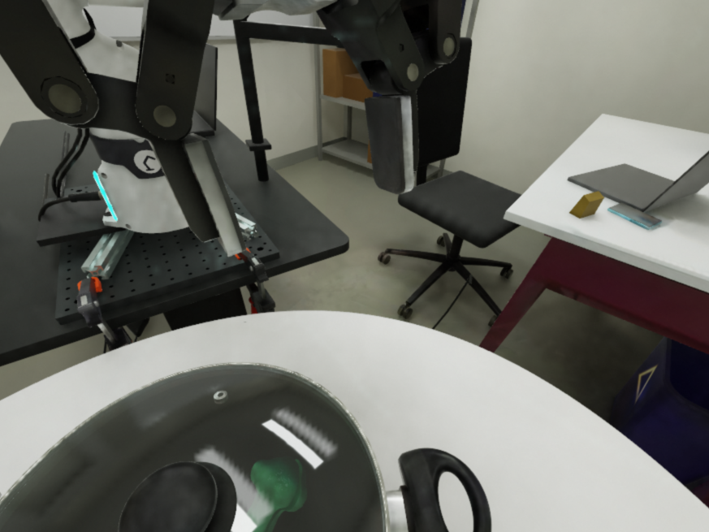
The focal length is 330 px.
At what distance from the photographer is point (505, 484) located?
31.7 centimetres

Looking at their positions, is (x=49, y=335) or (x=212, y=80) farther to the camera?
(x=212, y=80)

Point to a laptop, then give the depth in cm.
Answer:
(640, 188), 92.4 cm

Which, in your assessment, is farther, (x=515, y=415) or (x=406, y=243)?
(x=406, y=243)

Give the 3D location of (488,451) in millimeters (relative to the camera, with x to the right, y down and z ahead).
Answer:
(148, 203, 342)

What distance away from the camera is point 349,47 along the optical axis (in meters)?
0.127

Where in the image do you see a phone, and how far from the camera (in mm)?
(641, 221), 769 mm

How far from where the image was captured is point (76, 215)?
587 millimetres

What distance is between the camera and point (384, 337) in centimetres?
46.7

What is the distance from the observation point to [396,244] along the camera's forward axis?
2022mm

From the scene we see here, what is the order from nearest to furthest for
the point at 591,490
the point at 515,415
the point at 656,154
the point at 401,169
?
the point at 401,169, the point at 591,490, the point at 515,415, the point at 656,154

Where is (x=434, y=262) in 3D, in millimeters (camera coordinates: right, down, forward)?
(470, -15, 1882)

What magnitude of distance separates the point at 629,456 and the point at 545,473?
4.18 inches

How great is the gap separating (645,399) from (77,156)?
1.466 m

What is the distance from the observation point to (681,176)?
73.3 centimetres

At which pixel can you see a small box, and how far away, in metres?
(581, 208), 0.777 metres

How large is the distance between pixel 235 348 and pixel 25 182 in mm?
759

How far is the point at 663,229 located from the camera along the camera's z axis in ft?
2.496

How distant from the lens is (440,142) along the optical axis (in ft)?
4.996

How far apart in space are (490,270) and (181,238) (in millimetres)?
1653

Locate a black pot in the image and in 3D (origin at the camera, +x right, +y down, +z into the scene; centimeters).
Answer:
[421,512], at (4.6, 16.5, 20.9)

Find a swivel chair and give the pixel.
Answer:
[456, 197]
